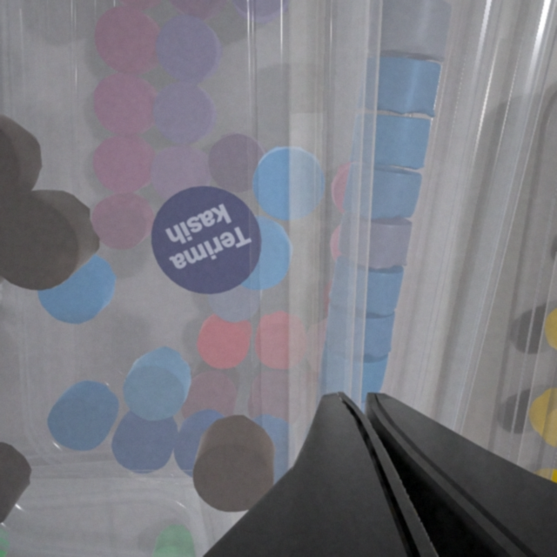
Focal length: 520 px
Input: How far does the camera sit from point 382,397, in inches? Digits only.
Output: 3.0
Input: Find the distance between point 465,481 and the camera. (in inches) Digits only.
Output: 1.7
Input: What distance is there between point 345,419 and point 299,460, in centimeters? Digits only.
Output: 1.7
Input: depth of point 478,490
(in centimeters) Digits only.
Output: 4.1
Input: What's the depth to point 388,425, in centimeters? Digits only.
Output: 6.1
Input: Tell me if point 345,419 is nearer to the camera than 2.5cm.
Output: no
